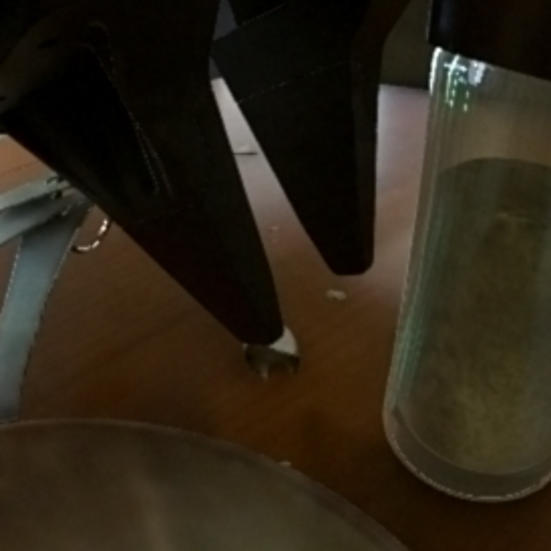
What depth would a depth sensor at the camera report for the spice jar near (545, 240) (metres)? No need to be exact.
The z-distance from the camera to the spice jar near (545, 240) is 0.06 m.
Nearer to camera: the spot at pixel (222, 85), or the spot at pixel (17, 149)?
For the spot at pixel (222, 85) versus the spot at pixel (17, 149), closer to the camera is the spot at pixel (17, 149).
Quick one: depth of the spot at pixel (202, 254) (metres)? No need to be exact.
The spot at pixel (202, 254) appears at a camera distance of 0.10 m.
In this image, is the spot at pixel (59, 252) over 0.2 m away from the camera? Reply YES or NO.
NO
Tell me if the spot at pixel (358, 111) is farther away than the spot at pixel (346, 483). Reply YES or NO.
YES
